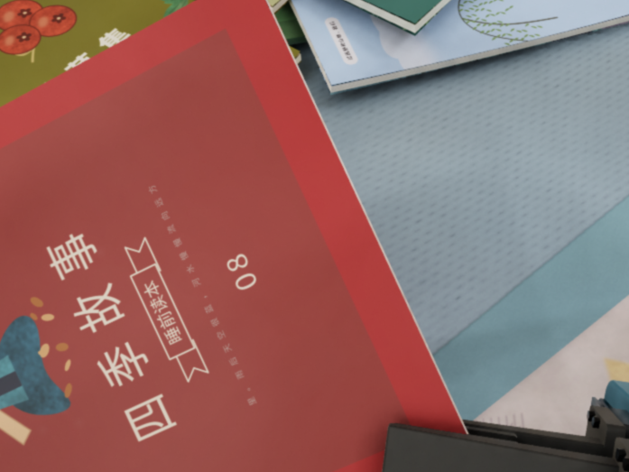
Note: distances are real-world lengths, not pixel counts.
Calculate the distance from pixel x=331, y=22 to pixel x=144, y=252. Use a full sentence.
Pixel x=144, y=252 lies at a distance from pixel x=331, y=22 of about 27.6 centimetres.
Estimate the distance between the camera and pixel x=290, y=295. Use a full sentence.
The distance from the camera to pixel x=290, y=295 is 22.4 centimetres.
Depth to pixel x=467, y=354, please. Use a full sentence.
The image puts pixel x=467, y=354 at a depth of 35.5 centimetres.
